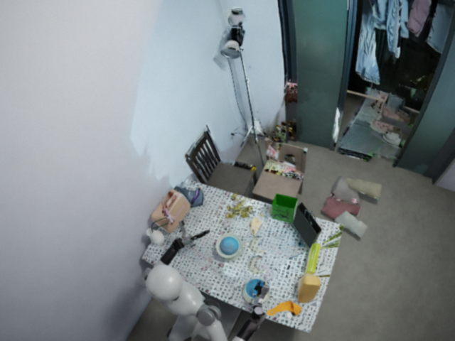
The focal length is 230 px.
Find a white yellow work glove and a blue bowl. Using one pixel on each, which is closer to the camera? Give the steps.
White yellow work glove: at (258, 222), depth ≈ 186.3 cm
Blue bowl: at (229, 245), depth ≈ 165.5 cm
Comparison: 165.5 < 186.3
Closer: blue bowl
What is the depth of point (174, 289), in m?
0.987
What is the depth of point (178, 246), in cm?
162.9
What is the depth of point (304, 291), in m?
1.331
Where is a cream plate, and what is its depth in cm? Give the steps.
Pixel: (228, 256)
Opposite edges: (219, 254), (237, 236)
Span in the image = √((237 − 219)² + (254 − 236)²) = 25 px
True span ≈ 19.8 cm
Distance from the camera = focal length × true span ÷ span in the image = 230 × 19.8 ÷ 25 = 182.2 cm
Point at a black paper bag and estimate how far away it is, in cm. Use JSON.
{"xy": [306, 226], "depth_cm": 153.1}
